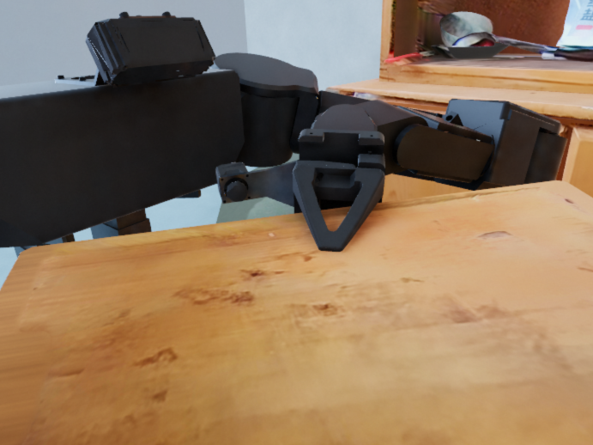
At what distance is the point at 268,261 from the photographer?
280mm

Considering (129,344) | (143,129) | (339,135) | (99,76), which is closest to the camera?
(129,344)

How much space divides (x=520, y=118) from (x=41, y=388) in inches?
20.80

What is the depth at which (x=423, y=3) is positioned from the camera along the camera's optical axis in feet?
3.683

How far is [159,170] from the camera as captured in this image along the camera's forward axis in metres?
0.432

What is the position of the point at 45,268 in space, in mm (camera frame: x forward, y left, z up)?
(280, 156, -29)

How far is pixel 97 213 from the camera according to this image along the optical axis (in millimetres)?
394

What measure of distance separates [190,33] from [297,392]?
0.288 meters

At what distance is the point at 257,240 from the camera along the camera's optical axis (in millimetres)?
301

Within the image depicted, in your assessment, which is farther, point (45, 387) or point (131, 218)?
point (131, 218)

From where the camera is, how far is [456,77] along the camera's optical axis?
3.040 feet

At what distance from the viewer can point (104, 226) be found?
0.574 m

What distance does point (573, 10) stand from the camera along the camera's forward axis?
996 millimetres

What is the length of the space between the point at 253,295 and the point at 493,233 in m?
0.165

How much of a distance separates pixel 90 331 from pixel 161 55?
207 mm

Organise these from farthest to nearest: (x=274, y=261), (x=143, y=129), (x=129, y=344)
(x=143, y=129)
(x=274, y=261)
(x=129, y=344)

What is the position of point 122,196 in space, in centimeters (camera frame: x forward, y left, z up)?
(40.8, 15.8, 2.4)

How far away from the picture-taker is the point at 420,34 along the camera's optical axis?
3.757ft

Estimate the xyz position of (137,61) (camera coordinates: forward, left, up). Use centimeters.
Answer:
(32.0, 11.2, 11.4)

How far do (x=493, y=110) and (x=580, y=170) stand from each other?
28.3 centimetres

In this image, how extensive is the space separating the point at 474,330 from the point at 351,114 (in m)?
0.243

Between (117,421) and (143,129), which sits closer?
(117,421)

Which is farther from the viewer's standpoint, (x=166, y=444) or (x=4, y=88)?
(x=4, y=88)
